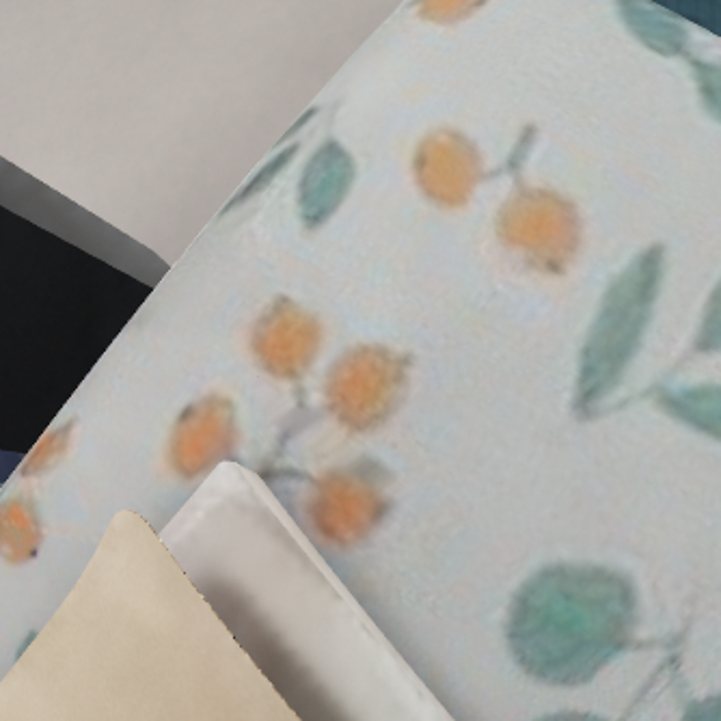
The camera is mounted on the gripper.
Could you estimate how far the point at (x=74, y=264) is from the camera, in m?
0.366m

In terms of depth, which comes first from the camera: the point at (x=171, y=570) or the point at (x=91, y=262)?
The point at (x=171, y=570)

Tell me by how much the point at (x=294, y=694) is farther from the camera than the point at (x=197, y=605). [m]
0.026m

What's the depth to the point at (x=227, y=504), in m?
0.166m

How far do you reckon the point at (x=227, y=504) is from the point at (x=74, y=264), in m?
0.251m

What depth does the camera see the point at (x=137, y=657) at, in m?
0.141m

